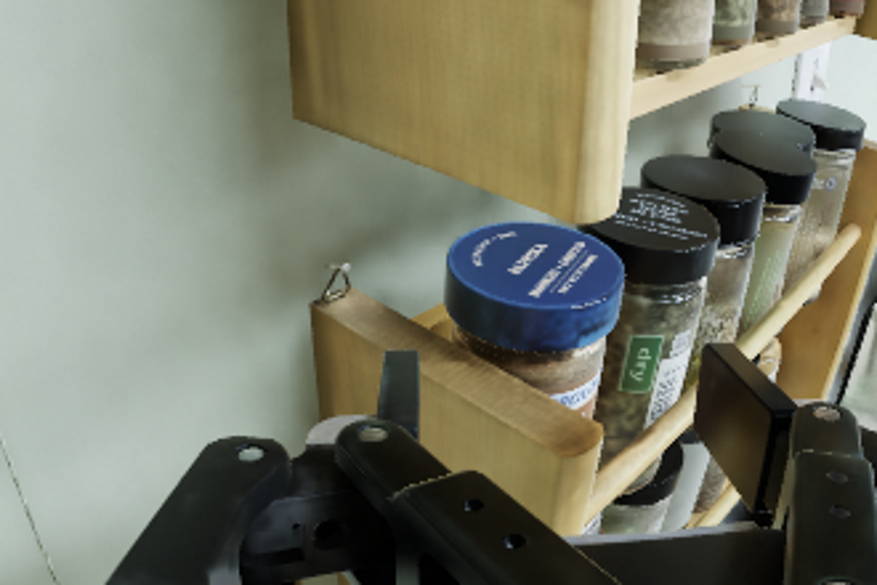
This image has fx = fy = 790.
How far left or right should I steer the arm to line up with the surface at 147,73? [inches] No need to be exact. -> 4 left
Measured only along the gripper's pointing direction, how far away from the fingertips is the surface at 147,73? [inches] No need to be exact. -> 1
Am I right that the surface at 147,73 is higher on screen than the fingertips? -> yes
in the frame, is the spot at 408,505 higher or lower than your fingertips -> lower
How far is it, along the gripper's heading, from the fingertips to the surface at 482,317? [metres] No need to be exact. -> 0.03
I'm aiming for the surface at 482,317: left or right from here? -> left
